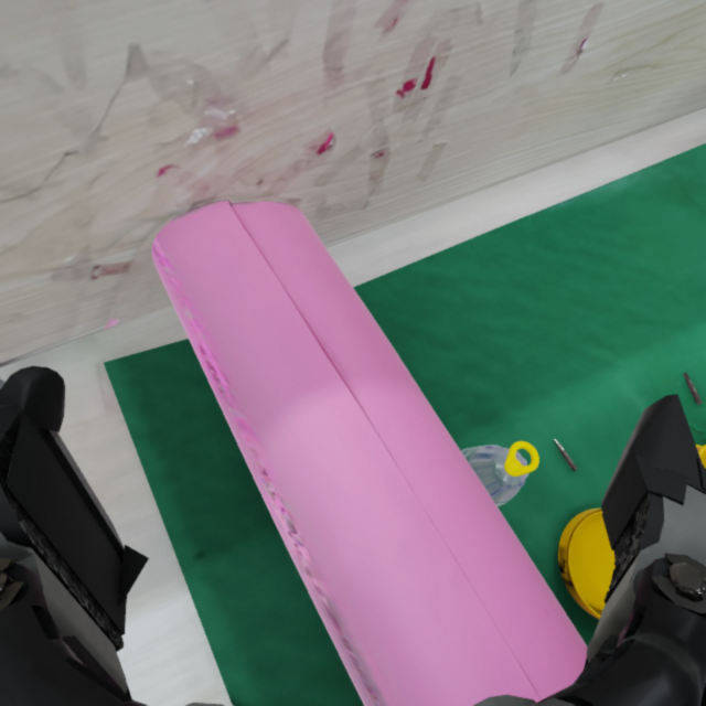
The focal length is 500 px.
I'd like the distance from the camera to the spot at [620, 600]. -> 0.082m from the camera.
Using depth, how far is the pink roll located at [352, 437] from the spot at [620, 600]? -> I get 0.193m.
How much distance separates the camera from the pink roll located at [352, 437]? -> It's 0.270m away.
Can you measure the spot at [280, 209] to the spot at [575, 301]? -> The distance is about 0.274m.
